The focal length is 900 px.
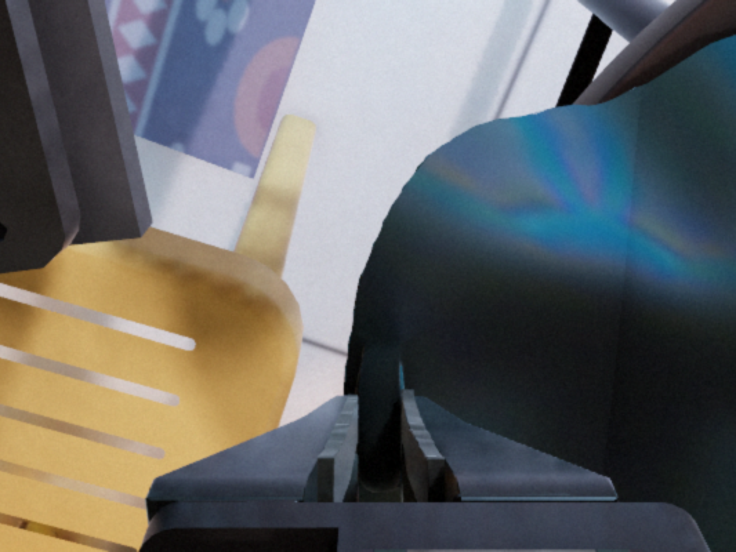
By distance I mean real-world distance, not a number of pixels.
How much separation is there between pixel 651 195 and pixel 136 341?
0.358 meters

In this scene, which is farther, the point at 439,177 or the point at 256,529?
the point at 439,177

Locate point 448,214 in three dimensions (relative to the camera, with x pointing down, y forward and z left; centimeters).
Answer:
(-1.4, 20.1, -1.8)

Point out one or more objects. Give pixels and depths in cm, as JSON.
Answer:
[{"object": "plastic stool", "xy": [246, 316], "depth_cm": 50.4}]

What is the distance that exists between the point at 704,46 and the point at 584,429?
10.2 cm

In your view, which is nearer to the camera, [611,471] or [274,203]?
[611,471]

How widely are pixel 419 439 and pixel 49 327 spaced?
16.23 inches

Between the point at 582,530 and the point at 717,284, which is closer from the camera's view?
the point at 582,530

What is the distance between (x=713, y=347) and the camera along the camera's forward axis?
233 millimetres

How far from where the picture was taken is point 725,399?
0.238 m

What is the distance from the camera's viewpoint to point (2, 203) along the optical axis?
0.185m

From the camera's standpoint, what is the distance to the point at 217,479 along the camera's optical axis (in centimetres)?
11.9

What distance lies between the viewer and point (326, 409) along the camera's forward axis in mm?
172

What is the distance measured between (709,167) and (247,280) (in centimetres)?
33.0

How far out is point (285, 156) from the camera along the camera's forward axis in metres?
0.771

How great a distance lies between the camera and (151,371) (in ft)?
1.700

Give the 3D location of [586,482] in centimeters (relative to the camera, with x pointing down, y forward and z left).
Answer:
(2.7, 11.8, -2.9)

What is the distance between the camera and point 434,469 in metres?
0.129
